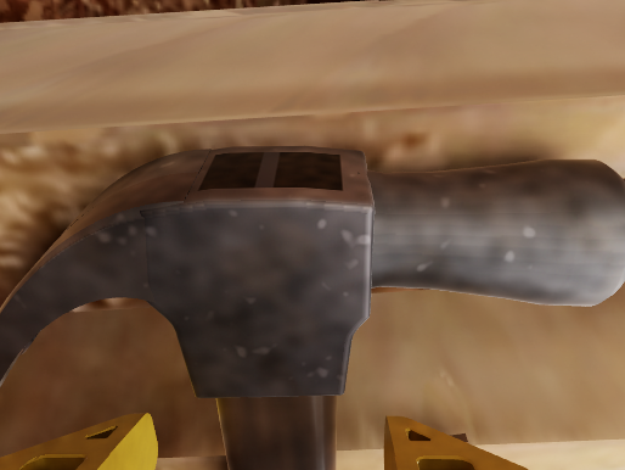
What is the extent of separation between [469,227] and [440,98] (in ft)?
0.101

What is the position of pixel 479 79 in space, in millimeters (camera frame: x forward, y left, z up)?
(104, -36, 34)

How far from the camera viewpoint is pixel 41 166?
0.322 feet

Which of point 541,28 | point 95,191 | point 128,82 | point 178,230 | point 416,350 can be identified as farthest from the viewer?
point 416,350

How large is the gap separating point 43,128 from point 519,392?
6.19 inches

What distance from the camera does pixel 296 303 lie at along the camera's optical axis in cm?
8.4

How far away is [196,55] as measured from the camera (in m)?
0.142

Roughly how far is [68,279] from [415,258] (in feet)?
0.189

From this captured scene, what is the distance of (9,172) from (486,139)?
9.5cm

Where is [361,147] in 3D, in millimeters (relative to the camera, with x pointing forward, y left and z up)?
(95, -10, 17)

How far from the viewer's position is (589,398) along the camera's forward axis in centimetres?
15.8

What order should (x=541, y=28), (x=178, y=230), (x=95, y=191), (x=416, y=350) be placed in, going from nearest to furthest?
1. (x=178, y=230)
2. (x=95, y=191)
3. (x=541, y=28)
4. (x=416, y=350)

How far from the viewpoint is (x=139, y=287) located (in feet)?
0.272

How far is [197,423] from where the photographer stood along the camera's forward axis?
158 mm

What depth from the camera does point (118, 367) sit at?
7.15 inches

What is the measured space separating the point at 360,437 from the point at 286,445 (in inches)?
1.94

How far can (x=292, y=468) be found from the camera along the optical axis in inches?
4.41

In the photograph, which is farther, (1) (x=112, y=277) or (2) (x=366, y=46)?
(2) (x=366, y=46)

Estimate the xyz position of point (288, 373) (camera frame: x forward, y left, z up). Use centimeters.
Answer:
(9.3, 0.4, -2.6)

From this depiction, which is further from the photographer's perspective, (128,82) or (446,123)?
(128,82)

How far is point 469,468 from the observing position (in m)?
0.092

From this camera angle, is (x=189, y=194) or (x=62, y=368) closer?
(x=189, y=194)

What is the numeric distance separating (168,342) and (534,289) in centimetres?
14.9
